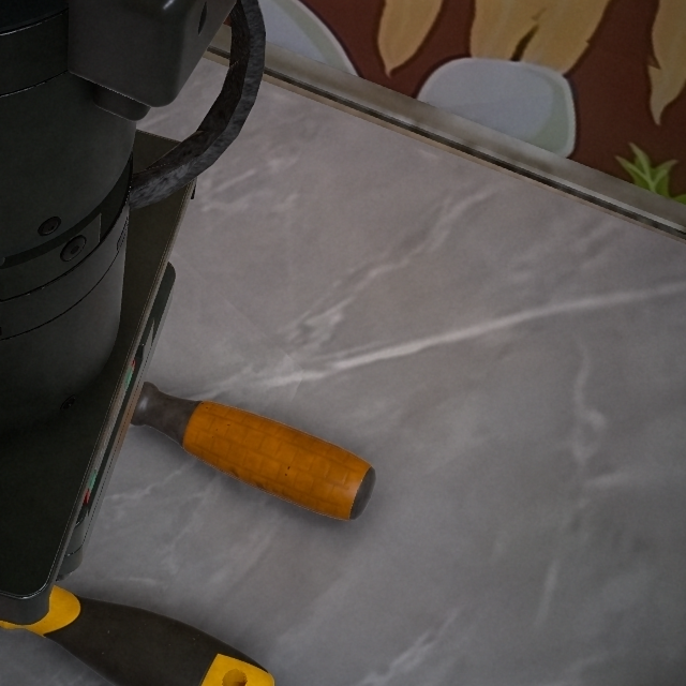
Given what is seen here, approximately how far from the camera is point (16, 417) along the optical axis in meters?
0.253

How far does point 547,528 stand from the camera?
514 mm

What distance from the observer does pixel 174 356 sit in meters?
0.536

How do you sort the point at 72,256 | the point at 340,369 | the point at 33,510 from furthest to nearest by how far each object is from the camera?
the point at 340,369 > the point at 33,510 > the point at 72,256

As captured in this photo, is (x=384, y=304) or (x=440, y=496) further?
(x=384, y=304)

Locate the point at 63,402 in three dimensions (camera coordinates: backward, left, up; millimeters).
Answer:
(-259, 49, -10)

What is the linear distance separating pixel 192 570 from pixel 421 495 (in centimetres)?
8.3

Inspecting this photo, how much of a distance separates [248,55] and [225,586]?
29.0 centimetres

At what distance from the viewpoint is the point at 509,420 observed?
1.755ft

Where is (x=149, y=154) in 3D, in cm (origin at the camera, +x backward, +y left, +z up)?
(-29.4, 3.8, 3.7)

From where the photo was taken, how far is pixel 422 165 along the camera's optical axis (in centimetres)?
59.1

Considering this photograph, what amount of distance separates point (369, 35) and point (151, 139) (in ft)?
1.224

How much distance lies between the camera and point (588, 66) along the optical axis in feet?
2.010

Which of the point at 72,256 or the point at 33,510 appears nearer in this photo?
the point at 72,256

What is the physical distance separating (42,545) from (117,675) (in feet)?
0.716

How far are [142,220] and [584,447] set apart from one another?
283mm

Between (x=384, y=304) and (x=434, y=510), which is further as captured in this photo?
(x=384, y=304)

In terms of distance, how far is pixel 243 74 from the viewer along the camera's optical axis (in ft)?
0.771

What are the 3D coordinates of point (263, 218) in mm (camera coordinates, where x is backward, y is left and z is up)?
(-571, 31, 48)

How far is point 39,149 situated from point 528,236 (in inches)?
15.76

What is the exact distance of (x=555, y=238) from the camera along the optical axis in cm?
57.8

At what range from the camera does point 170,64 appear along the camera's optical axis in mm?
178

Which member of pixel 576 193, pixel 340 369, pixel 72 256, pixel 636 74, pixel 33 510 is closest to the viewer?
pixel 72 256
